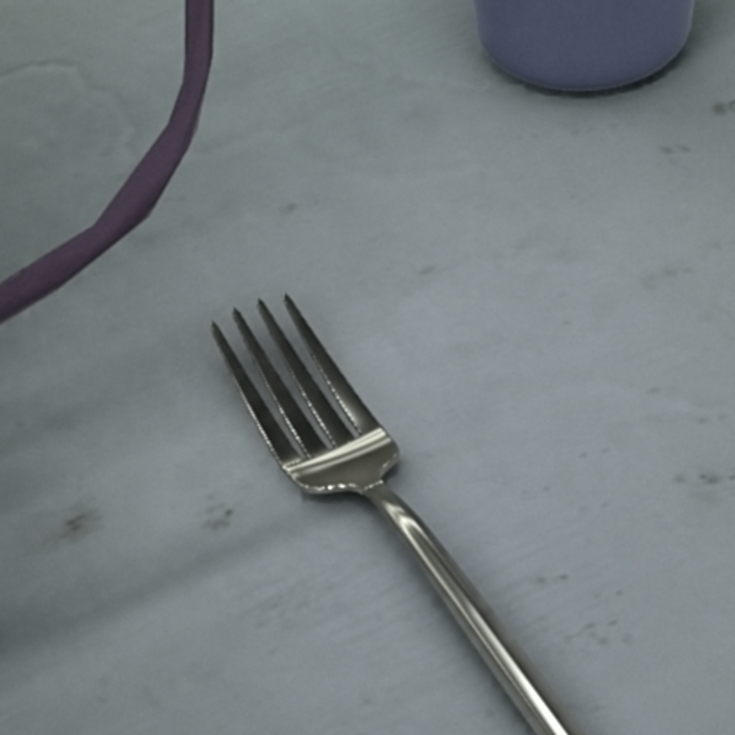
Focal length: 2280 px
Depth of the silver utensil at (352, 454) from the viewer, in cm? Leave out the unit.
54.9

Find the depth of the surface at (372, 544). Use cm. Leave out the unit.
52.9

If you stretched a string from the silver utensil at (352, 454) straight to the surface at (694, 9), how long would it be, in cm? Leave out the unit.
20.8

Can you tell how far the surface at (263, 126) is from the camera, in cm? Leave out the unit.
65.2

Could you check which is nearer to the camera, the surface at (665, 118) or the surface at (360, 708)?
surface at (360, 708)

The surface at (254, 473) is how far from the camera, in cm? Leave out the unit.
54.9

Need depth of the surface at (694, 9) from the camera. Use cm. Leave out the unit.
67.9

